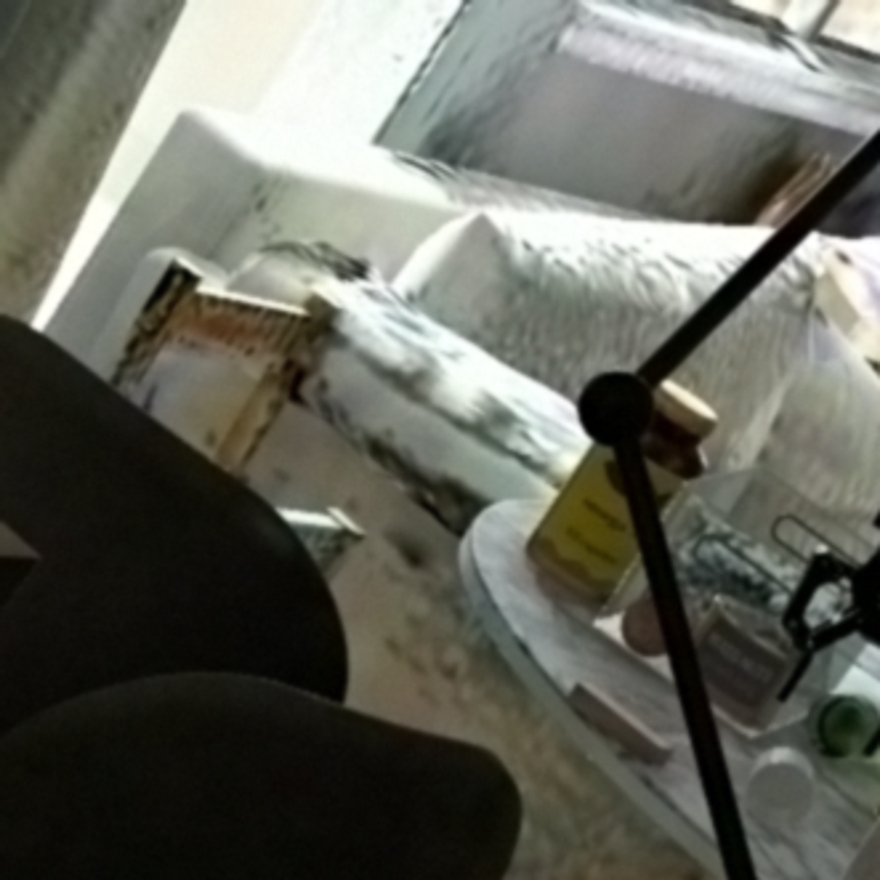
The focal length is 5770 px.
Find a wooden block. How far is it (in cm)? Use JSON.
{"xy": [610, 721], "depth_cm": 388.6}
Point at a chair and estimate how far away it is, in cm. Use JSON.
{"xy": [256, 865], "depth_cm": 330.7}
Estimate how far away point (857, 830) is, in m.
4.085
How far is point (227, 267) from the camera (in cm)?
557.5
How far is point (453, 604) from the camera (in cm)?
539.3
